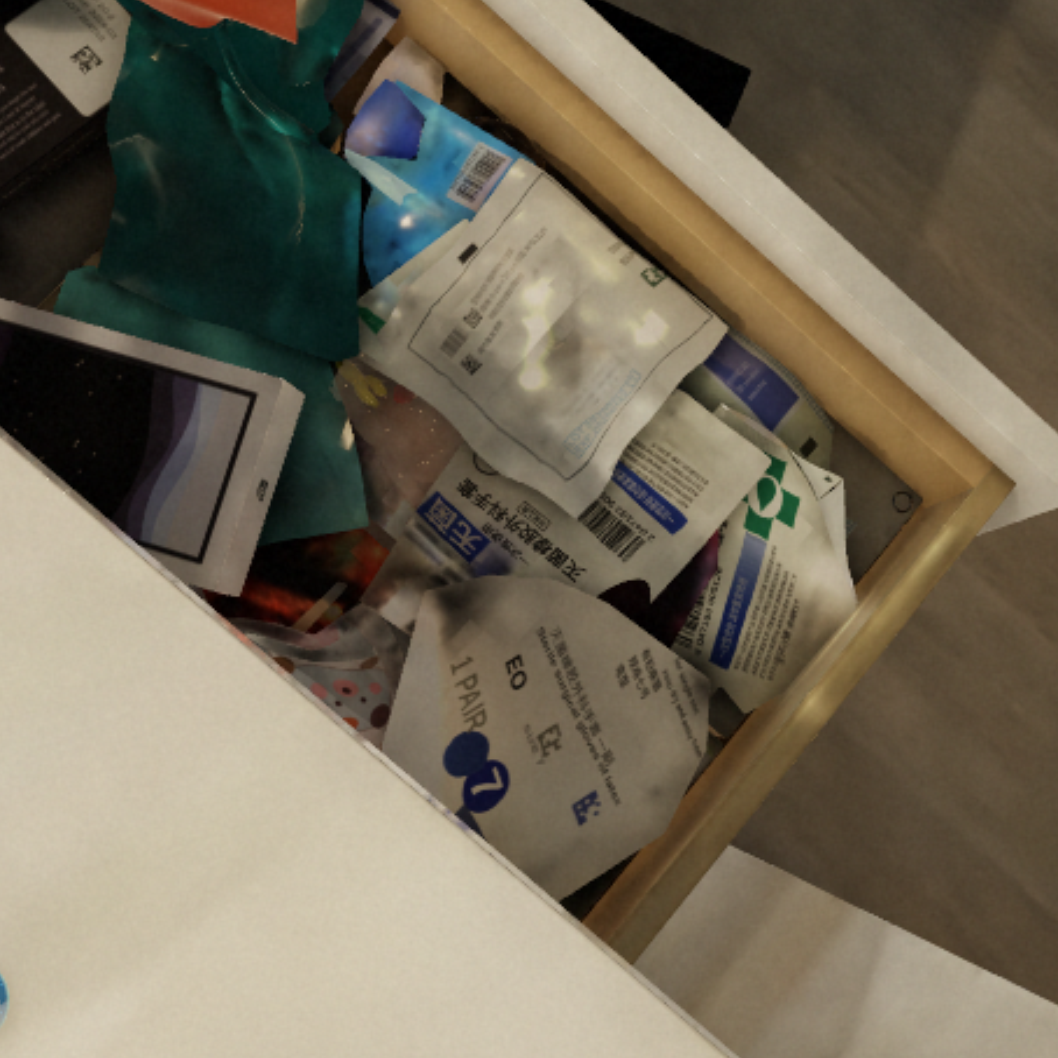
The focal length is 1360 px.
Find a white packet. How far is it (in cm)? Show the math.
Pixel: (490, 346)
Opposite edges: (443, 256), (645, 425)
Span in the image = √((645 − 443)² + (425 − 256)²) = 263 px
True span ≈ 12.4 cm
Depth = focal length × true span / span in the image = 1360 × 12.4 / 263 = 64.1 cm
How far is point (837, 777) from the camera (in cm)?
145.6
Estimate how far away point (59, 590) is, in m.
0.457
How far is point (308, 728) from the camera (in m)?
0.467
